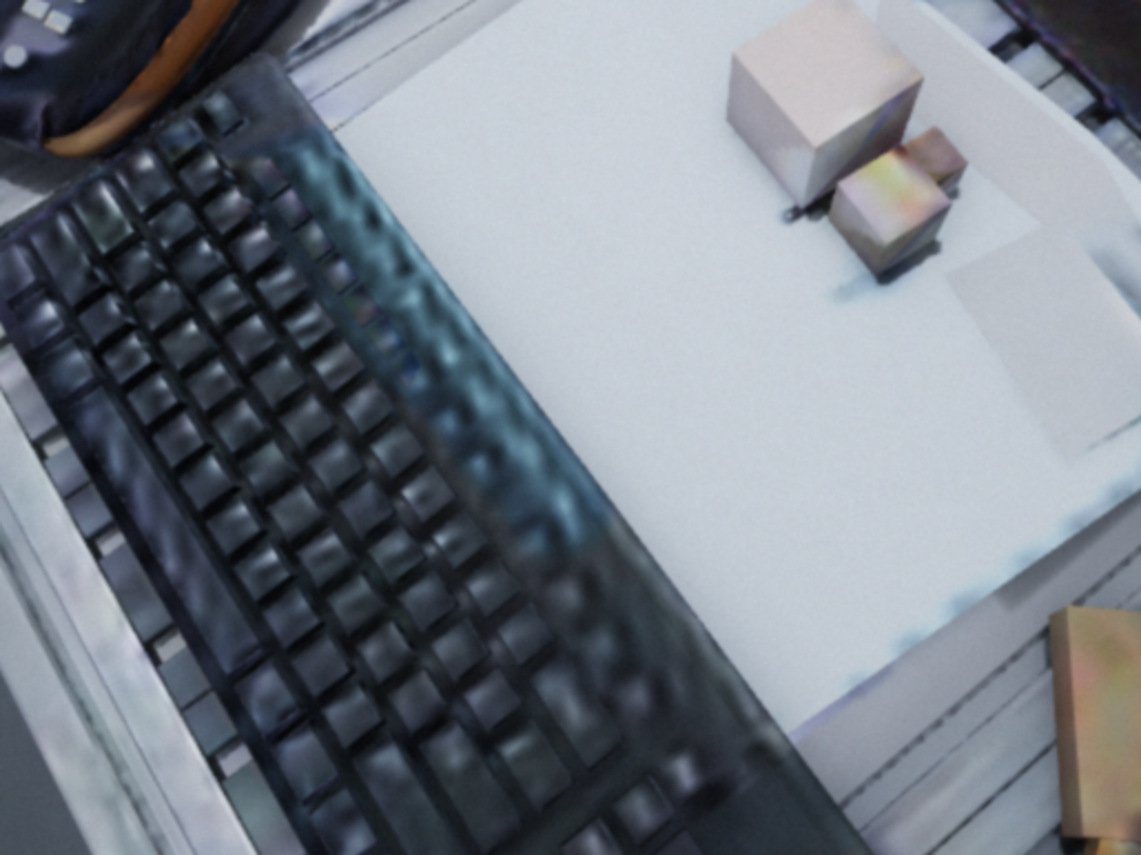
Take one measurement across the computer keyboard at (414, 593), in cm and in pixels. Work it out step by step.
True span ~ 14.1 cm
Edge pixels: (235, 727), (584, 467)
Span in pixels = sqrt((584 - 235)**2 + (727 - 467)**2) = 435 px
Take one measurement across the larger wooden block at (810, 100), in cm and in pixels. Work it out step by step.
True span ~ 6.9 cm
Edge pixels: (747, 143), (894, 45)
Span in pixels = sqrt((894 - 747)**2 + (143 - 45)**2) = 177 px
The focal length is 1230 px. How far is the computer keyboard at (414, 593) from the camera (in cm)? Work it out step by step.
Distance = focal length * true span / span in pixels = 1230 * 14.1 / 435 = 39.9 cm
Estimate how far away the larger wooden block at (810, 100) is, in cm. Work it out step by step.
Distance = focal length * true span / span in pixels = 1230 * 6.9 / 177 = 47.9 cm
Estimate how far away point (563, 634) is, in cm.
39.6
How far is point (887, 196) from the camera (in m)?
0.45
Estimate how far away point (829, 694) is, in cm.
40.6
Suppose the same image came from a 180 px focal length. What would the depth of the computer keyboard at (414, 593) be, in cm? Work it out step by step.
Distance = focal length * true span / span in pixels = 180 * 14.1 / 435 = 5.8 cm
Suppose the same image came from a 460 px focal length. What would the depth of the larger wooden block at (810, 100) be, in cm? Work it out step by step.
Distance = focal length * true span / span in pixels = 460 * 6.9 / 177 = 17.9 cm
